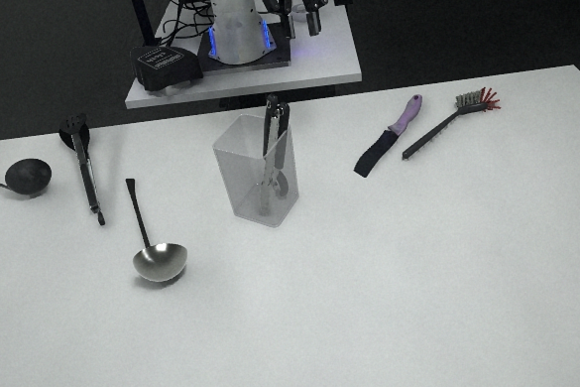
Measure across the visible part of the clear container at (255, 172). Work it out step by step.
Physical size: about 19.4 cm
Opposite edges: (248, 114), (262, 224)
Size in the image = sqrt((262 - 248)^2 + (224 - 114)^2) = 111 px
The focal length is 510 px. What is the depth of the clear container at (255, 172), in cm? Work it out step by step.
Depth = focal length * physical size / size in the image = 510 * 19.4 / 111 = 89.1 cm
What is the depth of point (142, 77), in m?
1.316
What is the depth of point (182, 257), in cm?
80.2
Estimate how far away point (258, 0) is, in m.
1.713
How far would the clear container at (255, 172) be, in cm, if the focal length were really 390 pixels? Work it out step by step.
Depth = focal length * physical size / size in the image = 390 * 19.4 / 111 = 68.2 cm
